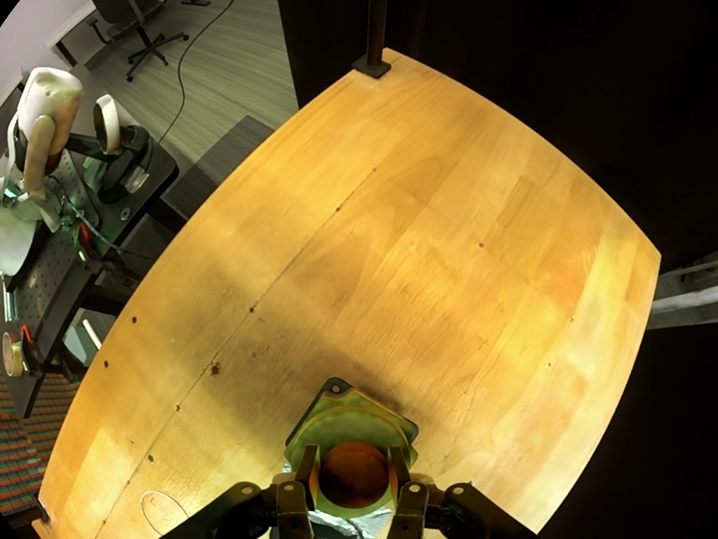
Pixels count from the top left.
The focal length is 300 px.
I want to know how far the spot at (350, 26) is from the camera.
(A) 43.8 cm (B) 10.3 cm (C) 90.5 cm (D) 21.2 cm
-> A
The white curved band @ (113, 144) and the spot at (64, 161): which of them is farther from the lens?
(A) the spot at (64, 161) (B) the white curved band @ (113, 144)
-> A
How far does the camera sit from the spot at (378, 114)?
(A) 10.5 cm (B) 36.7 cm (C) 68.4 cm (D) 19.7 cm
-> B
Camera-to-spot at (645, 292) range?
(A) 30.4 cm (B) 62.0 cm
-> A
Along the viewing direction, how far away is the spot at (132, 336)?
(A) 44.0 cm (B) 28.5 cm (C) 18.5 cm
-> B
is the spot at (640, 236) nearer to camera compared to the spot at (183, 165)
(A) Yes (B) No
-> A
